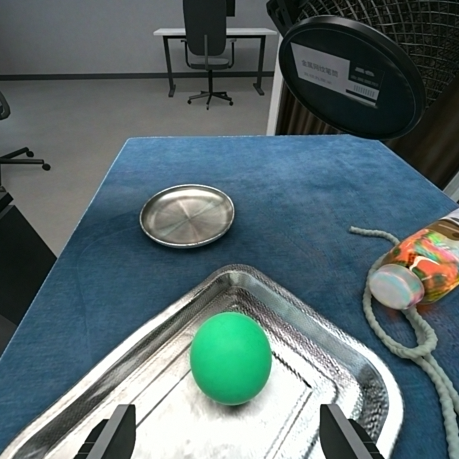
**Question:** tcp to the round dish at 182,216 along the approach axis, how far
[cm]
**Answer:** 23.8

**Question:** How far apart are the jaw tips and the drink bottle at 453,235, in cm?
**Answer:** 27.8

**Question:** fingers to the braided cord at 452,396 how far
[cm]
**Answer:** 19.8

